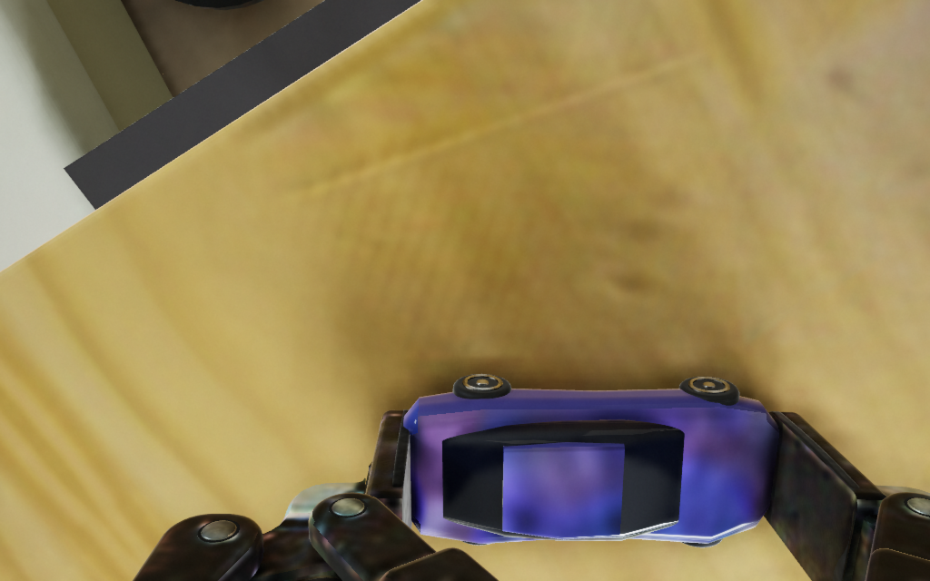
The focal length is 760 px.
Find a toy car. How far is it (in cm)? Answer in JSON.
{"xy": [542, 448], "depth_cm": 14.0}
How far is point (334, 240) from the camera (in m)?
0.154
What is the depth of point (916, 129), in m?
0.149
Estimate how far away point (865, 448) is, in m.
0.167
